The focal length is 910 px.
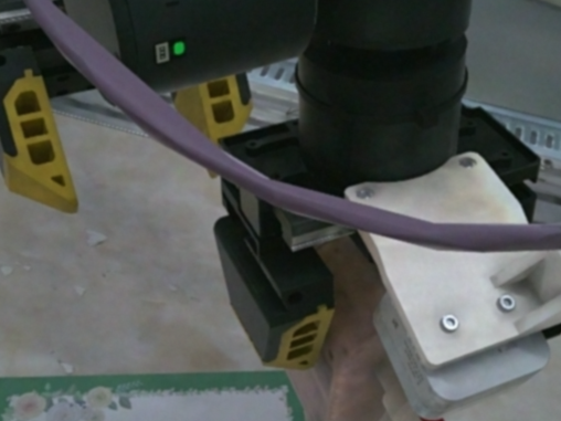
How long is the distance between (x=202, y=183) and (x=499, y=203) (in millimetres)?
345

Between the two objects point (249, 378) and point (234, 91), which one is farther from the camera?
point (249, 378)

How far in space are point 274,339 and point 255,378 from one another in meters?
0.186

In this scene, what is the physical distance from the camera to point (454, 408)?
0.280 meters

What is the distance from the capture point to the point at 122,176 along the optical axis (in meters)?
0.617

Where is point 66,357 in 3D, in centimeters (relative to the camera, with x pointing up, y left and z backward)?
(-8.2, 12.0, -51.3)

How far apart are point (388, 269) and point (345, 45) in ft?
0.241

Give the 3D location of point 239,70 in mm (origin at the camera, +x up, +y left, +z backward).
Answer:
(40, 12, -260)

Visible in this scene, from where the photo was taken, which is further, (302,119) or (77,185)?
(77,185)

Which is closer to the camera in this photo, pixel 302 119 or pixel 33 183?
pixel 302 119

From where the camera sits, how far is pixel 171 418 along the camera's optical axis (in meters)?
0.491

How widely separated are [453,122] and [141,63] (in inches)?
4.69

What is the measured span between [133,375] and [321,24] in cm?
28.7

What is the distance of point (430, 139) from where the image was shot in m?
0.302

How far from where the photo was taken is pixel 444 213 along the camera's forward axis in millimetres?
294

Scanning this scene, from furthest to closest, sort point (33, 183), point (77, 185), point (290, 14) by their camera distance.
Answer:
point (77, 185), point (33, 183), point (290, 14)

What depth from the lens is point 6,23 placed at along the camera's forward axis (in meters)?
0.419

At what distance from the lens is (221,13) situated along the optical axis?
0.781 feet

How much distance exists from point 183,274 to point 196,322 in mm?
37

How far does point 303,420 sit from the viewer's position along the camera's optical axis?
1.631 ft

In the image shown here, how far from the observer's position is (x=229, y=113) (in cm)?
45.2

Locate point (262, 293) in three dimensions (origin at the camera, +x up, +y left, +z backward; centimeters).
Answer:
(-3.0, 0.7, -32.9)

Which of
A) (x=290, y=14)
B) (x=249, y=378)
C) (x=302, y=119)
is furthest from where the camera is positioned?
(x=249, y=378)
